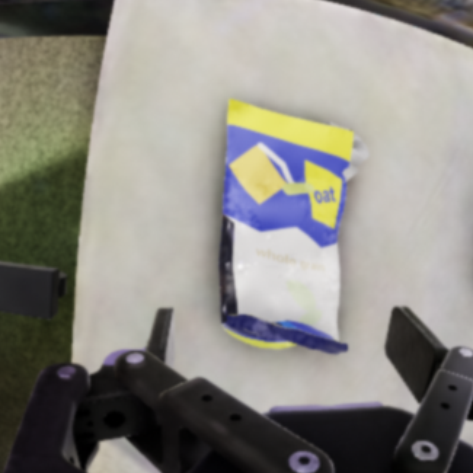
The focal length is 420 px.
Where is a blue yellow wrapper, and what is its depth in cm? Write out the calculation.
Position in the image: (271, 150)
Endpoints: (276, 348), (299, 119)
Size in pixels = √((299 - 276)² + (348 - 119)²) = 230 px
Real size ≈ 10.8 cm
Depth = focal length × real size / size in pixels = 420 × 10.8 / 230 = 19.7 cm
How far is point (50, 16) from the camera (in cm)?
43.2
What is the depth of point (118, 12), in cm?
17.6
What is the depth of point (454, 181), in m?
0.19
